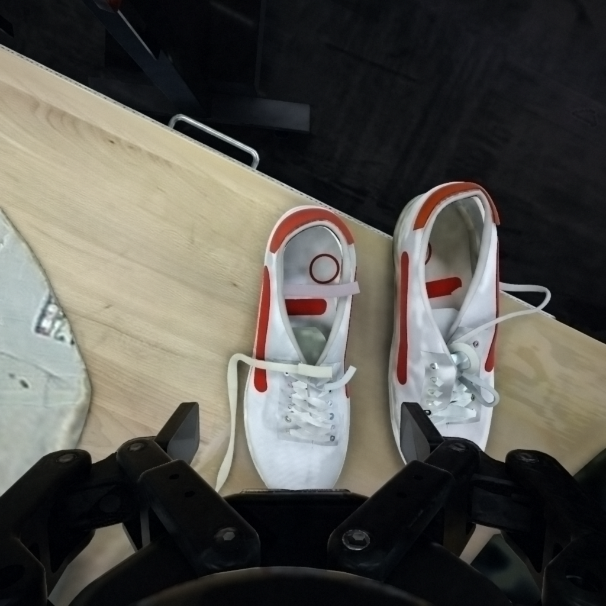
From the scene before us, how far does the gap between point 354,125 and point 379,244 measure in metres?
0.93

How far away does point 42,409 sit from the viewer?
0.33m

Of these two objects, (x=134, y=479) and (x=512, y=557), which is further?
(x=512, y=557)

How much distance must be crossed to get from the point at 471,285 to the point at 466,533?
179 millimetres

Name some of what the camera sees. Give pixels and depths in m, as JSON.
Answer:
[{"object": "white red sneaker", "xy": [454, 285], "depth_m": 0.304}]

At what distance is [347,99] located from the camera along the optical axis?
3.630 feet

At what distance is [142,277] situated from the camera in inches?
12.45

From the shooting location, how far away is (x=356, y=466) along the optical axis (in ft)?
1.12

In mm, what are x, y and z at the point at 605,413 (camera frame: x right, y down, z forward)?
(262, 96, 336)

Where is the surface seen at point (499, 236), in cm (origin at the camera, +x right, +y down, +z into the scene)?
(59.3, -20.1, 116.4)

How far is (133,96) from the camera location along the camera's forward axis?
1.01 metres

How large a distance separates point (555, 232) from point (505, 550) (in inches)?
43.21

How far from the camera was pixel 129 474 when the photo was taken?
106 mm

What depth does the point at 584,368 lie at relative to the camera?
330 millimetres

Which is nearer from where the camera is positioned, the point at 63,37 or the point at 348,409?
the point at 348,409

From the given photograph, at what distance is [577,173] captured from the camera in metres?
1.14

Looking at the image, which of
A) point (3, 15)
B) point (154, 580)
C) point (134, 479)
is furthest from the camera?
point (3, 15)

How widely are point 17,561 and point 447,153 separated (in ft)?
4.12
